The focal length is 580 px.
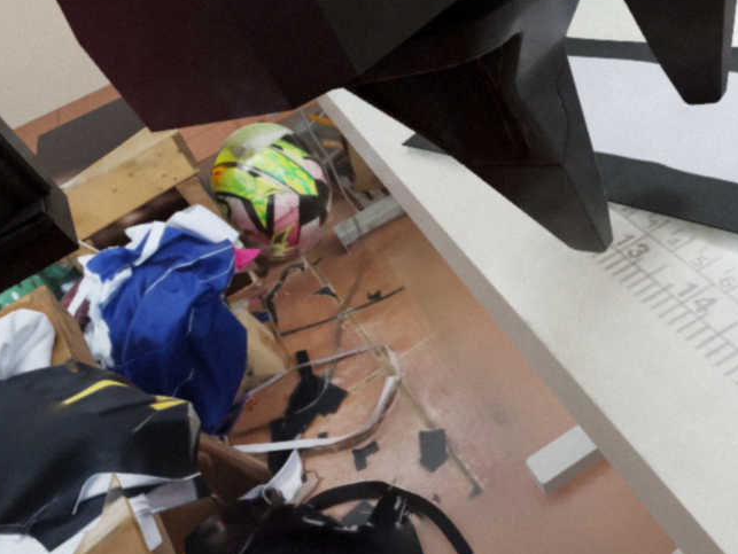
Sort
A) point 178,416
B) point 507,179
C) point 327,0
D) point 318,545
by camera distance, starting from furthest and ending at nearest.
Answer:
point 318,545
point 178,416
point 507,179
point 327,0

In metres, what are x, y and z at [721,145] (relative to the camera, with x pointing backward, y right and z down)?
(-0.173, 0.113, -0.042)

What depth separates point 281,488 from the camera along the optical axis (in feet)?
3.26

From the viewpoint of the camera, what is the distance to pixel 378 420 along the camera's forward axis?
1.03 meters

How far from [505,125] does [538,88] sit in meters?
0.01

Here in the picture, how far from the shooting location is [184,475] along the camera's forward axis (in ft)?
1.83

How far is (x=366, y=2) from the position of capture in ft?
0.19

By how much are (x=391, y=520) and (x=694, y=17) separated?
34.67 inches

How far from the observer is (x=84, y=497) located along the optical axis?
0.51 metres

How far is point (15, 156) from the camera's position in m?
0.26

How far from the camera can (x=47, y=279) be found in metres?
1.19

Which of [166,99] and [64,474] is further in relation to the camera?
[64,474]

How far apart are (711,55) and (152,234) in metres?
1.03

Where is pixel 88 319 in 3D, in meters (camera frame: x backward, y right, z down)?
(-1.030, -0.451, 0.070)

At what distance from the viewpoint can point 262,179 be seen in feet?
4.39

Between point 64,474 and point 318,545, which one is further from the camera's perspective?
point 318,545

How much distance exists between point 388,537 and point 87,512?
1.652ft
